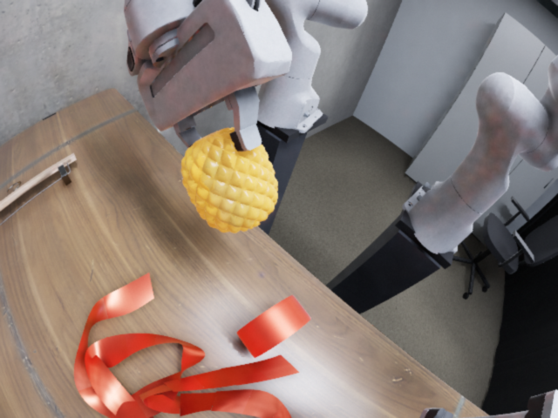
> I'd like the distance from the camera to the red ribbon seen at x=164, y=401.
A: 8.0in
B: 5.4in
A
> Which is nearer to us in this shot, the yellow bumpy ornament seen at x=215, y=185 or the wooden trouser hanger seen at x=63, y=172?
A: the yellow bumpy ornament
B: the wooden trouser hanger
A
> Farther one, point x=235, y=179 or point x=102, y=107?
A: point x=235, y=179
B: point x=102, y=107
B
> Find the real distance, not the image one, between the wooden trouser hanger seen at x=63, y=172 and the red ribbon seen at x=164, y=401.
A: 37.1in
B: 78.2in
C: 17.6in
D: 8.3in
C
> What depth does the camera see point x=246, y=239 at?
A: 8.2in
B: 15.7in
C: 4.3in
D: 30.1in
B
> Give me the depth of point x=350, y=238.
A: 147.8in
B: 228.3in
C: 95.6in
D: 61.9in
D
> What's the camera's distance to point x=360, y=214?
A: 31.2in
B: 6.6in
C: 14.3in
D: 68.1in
D
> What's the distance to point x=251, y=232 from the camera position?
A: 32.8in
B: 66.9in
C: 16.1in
C
